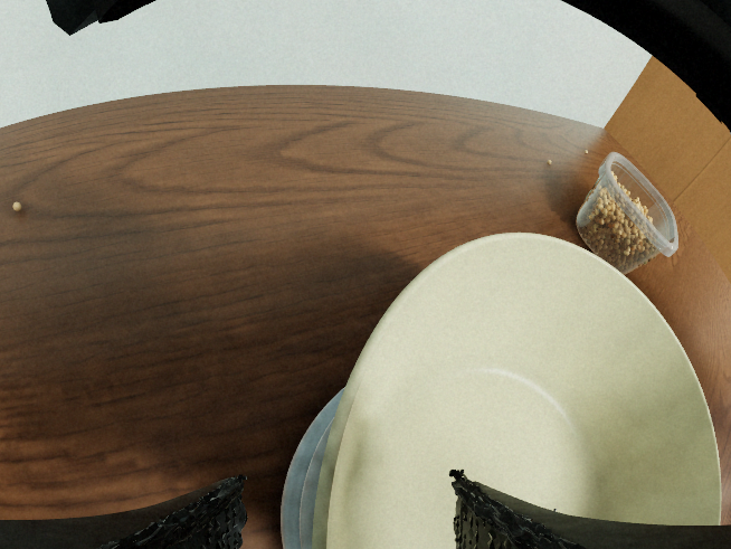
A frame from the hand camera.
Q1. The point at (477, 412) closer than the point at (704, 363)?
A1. yep

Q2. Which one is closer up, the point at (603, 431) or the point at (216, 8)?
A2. the point at (603, 431)

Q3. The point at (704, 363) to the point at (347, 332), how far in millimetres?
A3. ~479 mm

